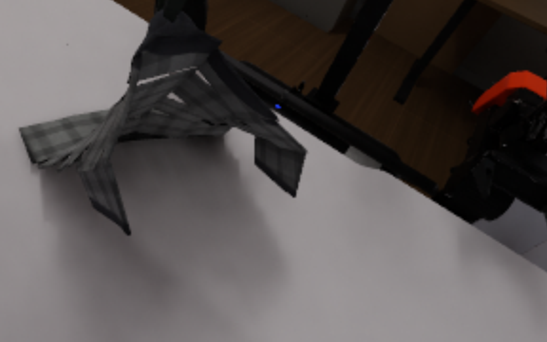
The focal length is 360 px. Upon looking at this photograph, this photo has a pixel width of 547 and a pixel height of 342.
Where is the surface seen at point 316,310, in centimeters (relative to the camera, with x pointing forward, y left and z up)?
(49.2, -4.7, -17.4)

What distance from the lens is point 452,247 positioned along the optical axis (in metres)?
0.647

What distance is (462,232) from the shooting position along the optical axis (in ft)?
2.222

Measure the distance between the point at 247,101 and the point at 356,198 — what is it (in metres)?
0.336

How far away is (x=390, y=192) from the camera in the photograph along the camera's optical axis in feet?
2.223

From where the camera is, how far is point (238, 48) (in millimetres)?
2138

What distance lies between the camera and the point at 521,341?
579mm

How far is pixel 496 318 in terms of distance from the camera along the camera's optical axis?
1.930 ft

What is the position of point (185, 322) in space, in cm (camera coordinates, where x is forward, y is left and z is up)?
(42.5, 10.8, -16.9)

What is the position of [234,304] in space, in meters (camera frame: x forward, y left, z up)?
(0.457, 0.055, -0.159)

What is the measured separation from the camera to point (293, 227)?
1.831 ft

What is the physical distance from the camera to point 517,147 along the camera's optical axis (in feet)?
2.027

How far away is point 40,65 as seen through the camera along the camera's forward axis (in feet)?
1.887
